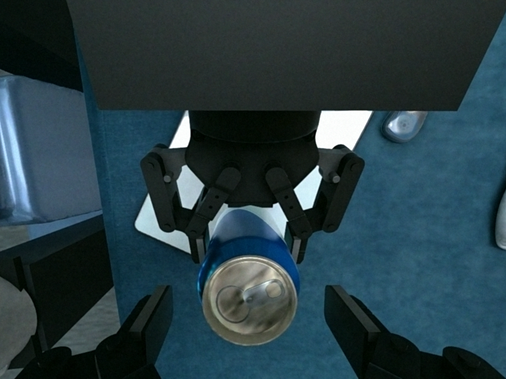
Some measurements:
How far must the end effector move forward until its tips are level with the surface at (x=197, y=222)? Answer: Still 0.032m.
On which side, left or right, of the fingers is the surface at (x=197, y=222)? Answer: Confirmed: left.
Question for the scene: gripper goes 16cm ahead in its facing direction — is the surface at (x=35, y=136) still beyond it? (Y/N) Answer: Y
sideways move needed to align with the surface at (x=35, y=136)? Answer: 0.345m left or so.
